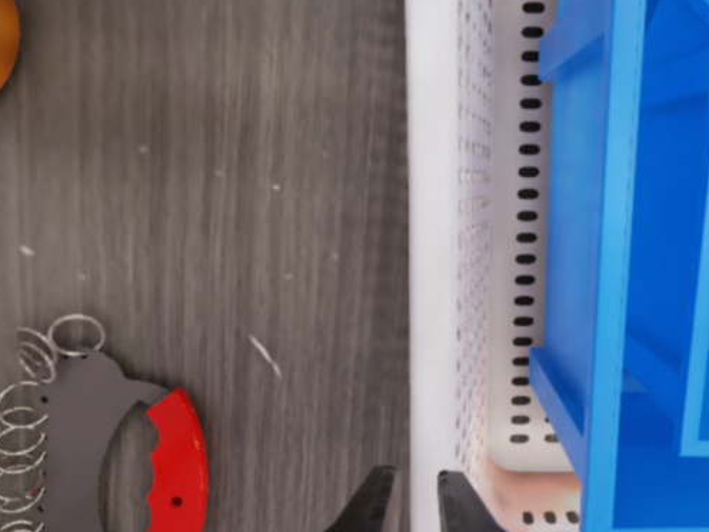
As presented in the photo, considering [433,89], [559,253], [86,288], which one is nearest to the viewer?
[433,89]

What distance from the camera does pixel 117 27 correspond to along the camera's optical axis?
0.266 m

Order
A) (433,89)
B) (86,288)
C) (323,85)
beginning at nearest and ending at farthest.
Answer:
(433,89)
(323,85)
(86,288)

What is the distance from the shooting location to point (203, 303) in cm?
28.5

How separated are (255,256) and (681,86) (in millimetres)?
195

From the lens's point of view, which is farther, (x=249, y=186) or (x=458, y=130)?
(x=249, y=186)

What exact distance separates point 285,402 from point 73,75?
0.593ft

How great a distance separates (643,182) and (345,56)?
142 millimetres

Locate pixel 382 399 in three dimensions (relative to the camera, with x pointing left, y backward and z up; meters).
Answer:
(-0.015, -0.284, -0.068)

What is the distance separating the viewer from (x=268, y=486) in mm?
299

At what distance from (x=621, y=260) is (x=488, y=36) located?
0.112m

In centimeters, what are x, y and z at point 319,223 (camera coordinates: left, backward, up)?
(1.6, -27.1, 2.0)

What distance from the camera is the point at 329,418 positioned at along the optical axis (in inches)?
11.36

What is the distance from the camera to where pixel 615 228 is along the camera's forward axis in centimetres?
15.7

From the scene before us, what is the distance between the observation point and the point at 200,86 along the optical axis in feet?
0.873

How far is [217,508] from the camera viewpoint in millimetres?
305

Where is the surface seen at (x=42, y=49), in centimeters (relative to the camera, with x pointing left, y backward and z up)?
(13.8, -27.2, 9.7)

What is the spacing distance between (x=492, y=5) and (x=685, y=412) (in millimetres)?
175

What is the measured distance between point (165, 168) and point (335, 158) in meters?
0.079

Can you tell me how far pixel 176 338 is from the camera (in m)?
0.290

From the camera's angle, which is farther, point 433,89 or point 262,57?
point 262,57

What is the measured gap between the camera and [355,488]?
294 mm

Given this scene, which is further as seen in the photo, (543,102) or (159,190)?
(159,190)
